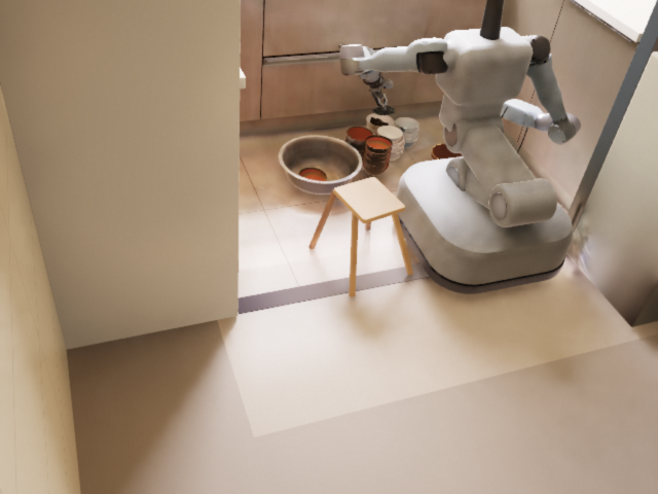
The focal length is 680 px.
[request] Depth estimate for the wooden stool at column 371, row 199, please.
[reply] About 2.47 m.
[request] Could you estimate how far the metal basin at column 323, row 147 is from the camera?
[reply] The metal basin at column 323, row 147 sits about 3.14 m away.
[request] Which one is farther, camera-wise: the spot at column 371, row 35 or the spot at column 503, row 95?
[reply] The spot at column 371, row 35, it's more distant.
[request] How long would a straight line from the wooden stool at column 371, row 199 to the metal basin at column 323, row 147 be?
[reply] I'd say 0.75 m.
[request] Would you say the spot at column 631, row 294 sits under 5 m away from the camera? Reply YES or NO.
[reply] YES
